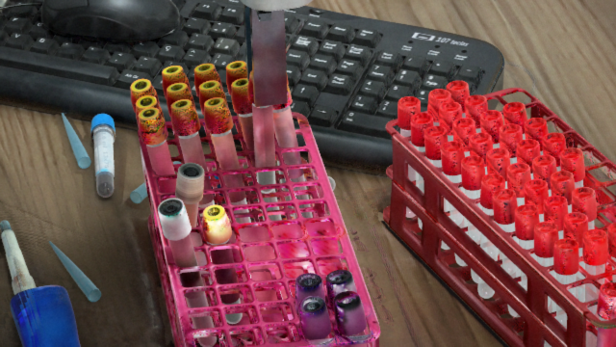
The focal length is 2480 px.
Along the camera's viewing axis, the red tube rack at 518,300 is 1.5m out.
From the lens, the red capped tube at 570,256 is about 1.4m away.
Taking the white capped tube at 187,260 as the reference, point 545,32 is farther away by 0.4m.
